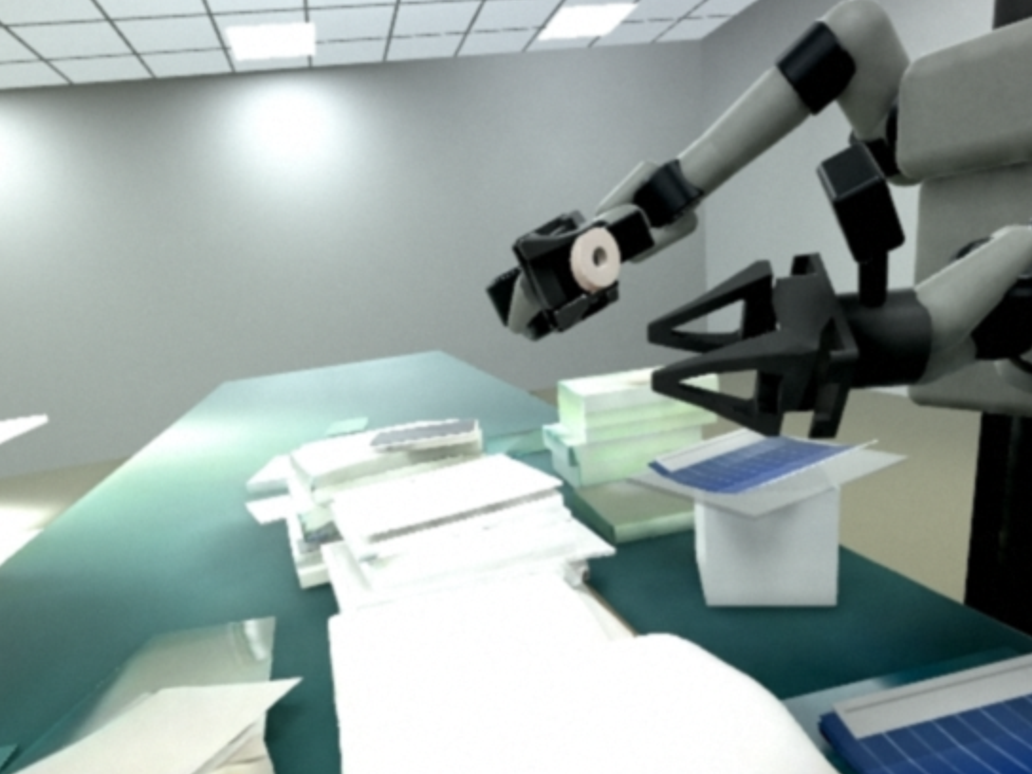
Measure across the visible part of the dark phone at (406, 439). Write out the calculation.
Physical span: about 15.3 cm
Edge pixels: (368, 445), (477, 429)
Span in pixels = sqrt((477 - 368)^2 + (445 - 429)^2) = 110 px
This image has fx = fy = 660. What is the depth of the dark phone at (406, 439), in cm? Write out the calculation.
Depth = focal length * physical span / span in pixels = 660 * 15.3 / 110 = 91.8 cm
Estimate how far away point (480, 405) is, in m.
1.994
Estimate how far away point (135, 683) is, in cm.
70.4
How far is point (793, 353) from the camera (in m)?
0.346
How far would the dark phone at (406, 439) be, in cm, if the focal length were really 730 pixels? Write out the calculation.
Depth = focal length * physical span / span in pixels = 730 * 15.3 / 110 = 101.5 cm
